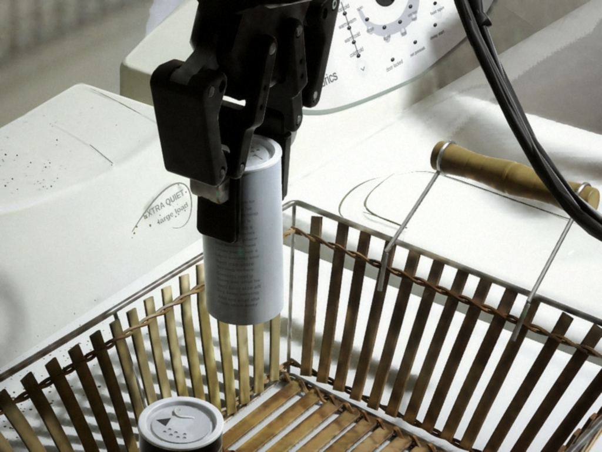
The 3D distance between point (x=19, y=70) and the slatted basket at (x=525, y=188) comes to 69 cm.
The estimated depth of point (x=47, y=137) from the camera is 104 cm.
Measured from the camera, point (x=248, y=200) is 71 cm away.
The camera sees the slatted basket at (x=525, y=188) at a depth of 85 cm.
From where the picture was taken, point (x=521, y=165) is about 86 cm away.
Comparing point (x=263, y=159) and point (x=44, y=22), the more distant object is point (x=44, y=22).
Taking depth into account, point (x=44, y=22) and point (x=47, y=137) are 41 cm apart.
Checking point (x=430, y=146) against point (x=19, y=70), the one with less depth is point (x=430, y=146).
